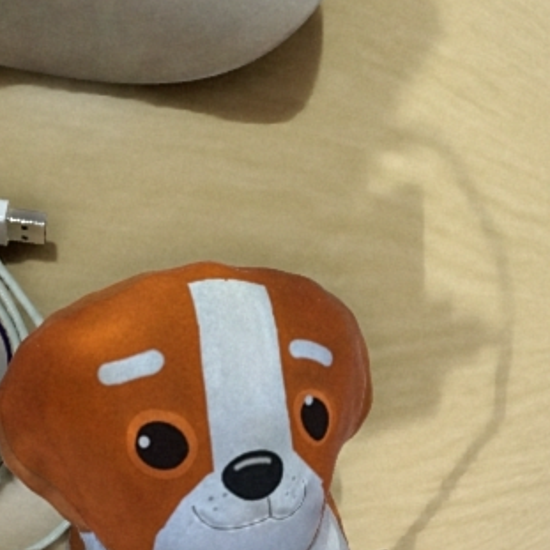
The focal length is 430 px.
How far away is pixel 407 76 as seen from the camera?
0.539ft

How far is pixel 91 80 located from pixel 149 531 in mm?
127

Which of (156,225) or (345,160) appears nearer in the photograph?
(156,225)

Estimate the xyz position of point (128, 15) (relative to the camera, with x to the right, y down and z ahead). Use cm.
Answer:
(-3.7, -7.2, 9.8)

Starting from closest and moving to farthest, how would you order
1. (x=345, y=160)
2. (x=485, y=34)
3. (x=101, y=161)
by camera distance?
(x=101, y=161) < (x=345, y=160) < (x=485, y=34)

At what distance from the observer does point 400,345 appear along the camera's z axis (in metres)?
0.165

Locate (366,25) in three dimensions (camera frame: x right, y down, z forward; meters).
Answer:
(0.043, -0.101, 0.157)

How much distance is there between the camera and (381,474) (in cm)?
16.6

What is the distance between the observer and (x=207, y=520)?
0.076m

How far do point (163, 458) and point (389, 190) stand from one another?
126mm

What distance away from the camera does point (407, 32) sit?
0.165 metres

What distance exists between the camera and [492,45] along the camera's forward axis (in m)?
0.188

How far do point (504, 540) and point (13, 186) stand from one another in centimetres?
31.6

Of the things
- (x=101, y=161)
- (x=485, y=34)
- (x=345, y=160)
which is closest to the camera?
(x=101, y=161)

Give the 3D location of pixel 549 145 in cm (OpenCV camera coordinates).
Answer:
(15.9, -6.9, 20.5)

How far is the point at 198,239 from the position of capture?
0.438ft

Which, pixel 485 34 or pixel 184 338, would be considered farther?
pixel 485 34

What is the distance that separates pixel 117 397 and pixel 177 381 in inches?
0.48

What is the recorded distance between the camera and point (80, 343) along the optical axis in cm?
7.9

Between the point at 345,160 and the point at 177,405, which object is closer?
the point at 177,405

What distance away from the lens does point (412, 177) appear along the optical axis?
0.165 meters

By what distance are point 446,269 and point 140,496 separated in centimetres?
14.6
